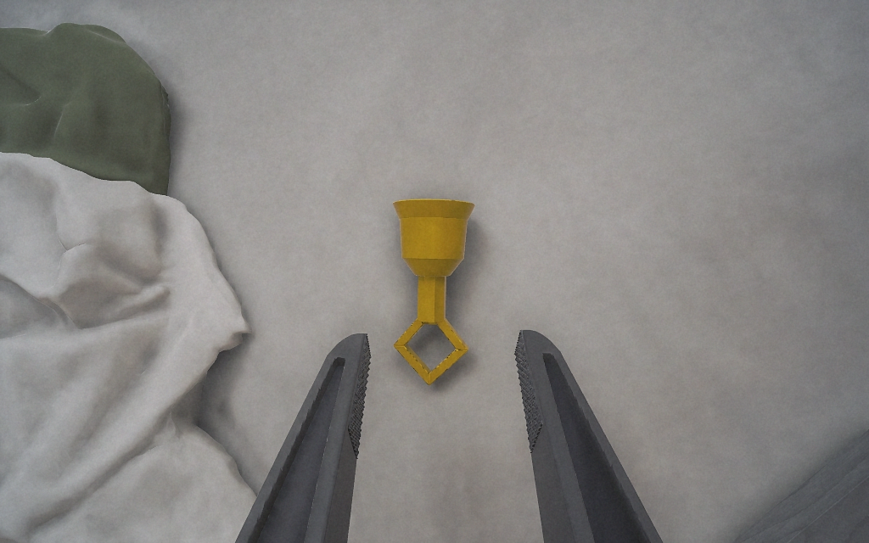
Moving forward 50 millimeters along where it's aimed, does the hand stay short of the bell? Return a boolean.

false

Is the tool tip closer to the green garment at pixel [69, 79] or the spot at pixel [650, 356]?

spot at pixel [650, 356]

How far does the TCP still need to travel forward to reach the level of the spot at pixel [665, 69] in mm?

91

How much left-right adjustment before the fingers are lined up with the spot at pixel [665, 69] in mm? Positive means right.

79

